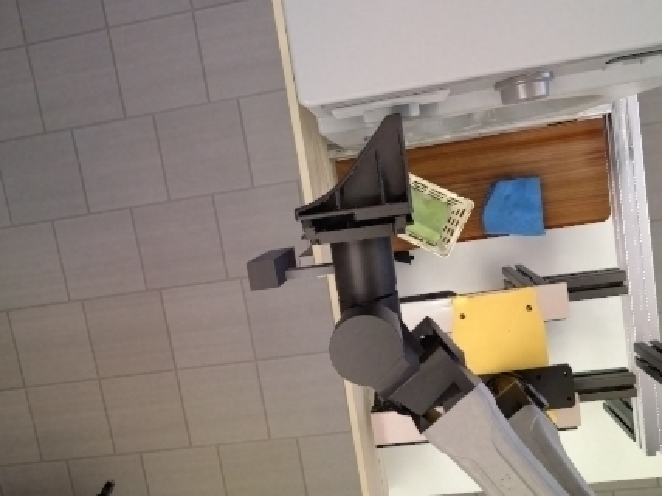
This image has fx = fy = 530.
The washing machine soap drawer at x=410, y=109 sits 0.471 m from the camera.
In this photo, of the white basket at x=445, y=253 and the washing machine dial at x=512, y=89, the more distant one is the white basket.
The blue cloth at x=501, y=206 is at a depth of 0.886 m.
